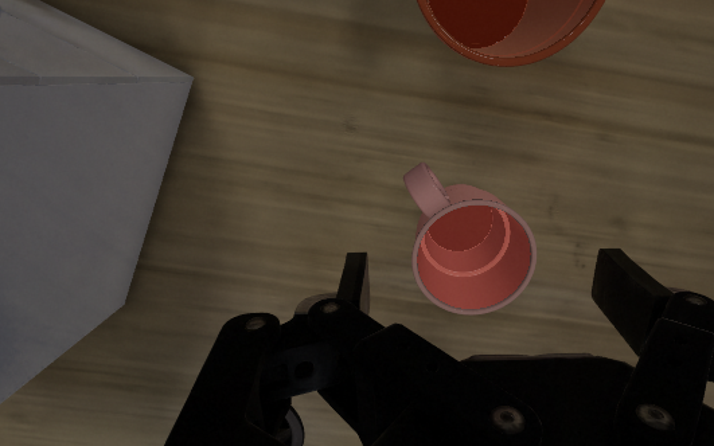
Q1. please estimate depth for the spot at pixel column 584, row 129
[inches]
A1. 9.4 inches

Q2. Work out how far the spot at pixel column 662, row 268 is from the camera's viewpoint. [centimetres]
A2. 25.9 centimetres

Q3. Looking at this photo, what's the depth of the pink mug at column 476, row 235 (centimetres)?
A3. 26.5 centimetres

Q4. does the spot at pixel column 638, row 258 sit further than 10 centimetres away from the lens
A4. yep

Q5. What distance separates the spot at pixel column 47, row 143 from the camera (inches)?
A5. 6.8 inches

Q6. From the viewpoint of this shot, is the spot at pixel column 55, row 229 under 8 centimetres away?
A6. nope

